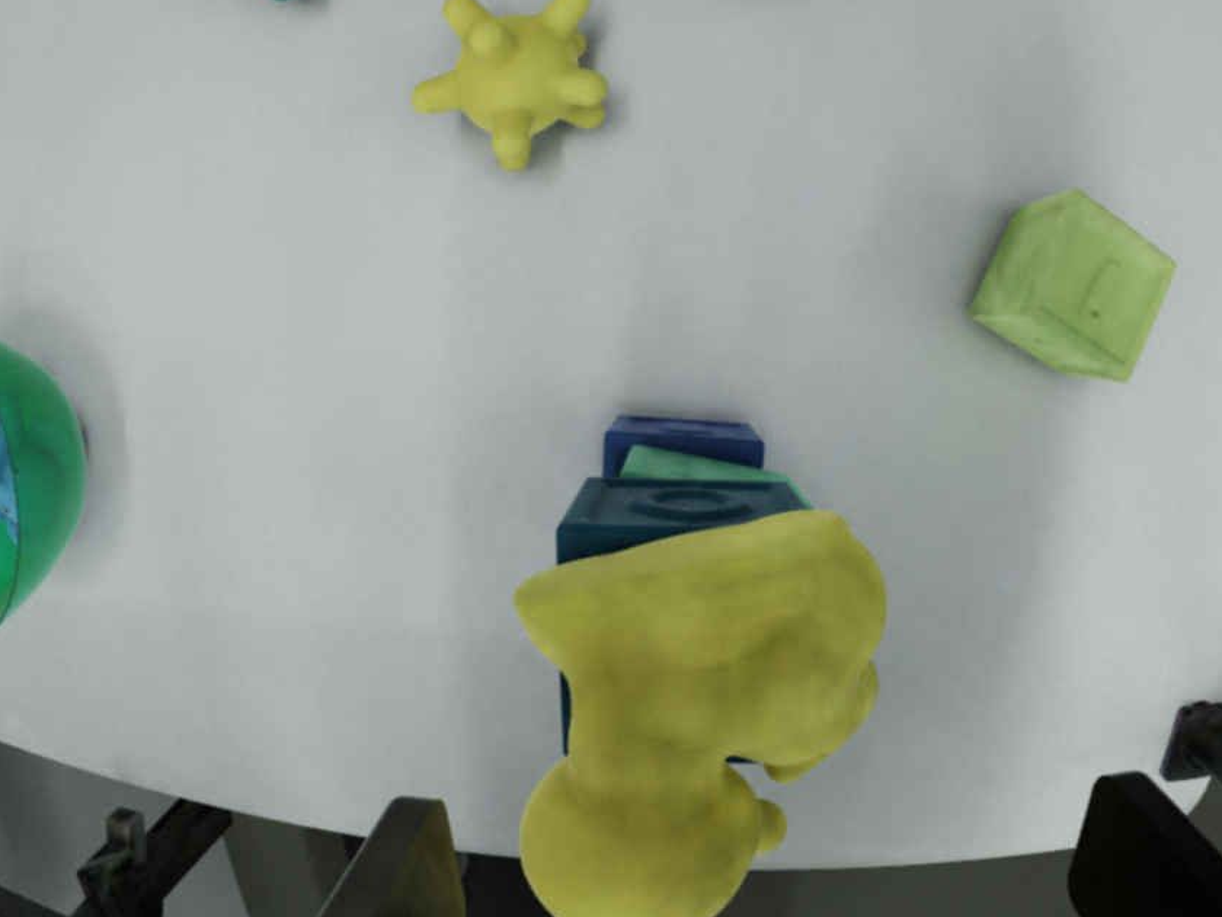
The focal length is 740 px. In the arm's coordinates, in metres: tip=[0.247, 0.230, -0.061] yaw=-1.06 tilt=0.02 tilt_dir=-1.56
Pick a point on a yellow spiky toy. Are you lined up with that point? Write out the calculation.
Yellow spiky toy: at (499, 88)
Spot straight below the gripper: (755, 713)
Offset right in the picture ≈ -0.074 m
Offset up in the picture ≈ 0.152 m
Picture right, in the arm's axes = (cos(yaw), sin(yaw)) = (cos(-1.06), sin(-1.06)) = (0.489, -0.872)
Picture up, in the arm's axes = (-sin(yaw), cos(yaw)) = (0.872, 0.489)
Move = offset right * picture right + offset up * picture up = -0.074 * (0.489, -0.872) + 0.152 * (0.872, 0.489) = (0.096, 0.139) m
Target = tip + move = (0.247, 0.230) + (0.096, 0.139) = (0.343, 0.369) m
Distance to move = sqrt(0.096^2 + 0.139^2) = 0.169 m
Lined up (within 0.02 m)? 0.169 >= 0.02, so no
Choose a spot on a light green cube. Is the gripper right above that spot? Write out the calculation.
Light green cube: at (1069, 256)
Spot straight below the gripper: (755, 713)
Offset right in the picture ≈ 0.129 m
Offset up in the picture ≈ 0.096 m
Picture right, in the arm's axes = (cos(yaw), sin(yaw)) = (cos(-1.06), sin(-1.06)) = (0.489, -0.872)
Picture up, in the arm's axes = (-sin(yaw), cos(yaw)) = (0.872, 0.489)
Move = offset right * picture right + offset up * picture up = 0.129 * (0.489, -0.872) + 0.096 * (0.872, 0.489) = (0.147, -0.066) m
Target = tip + move = (0.247, 0.230) + (0.147, -0.066) = (0.394, 0.164) m
Distance to move = sqrt(0.147^2 + (-0.066)^2) = 0.161 m
Lined up (within 0.02 m)? 0.161 >= 0.02, so no
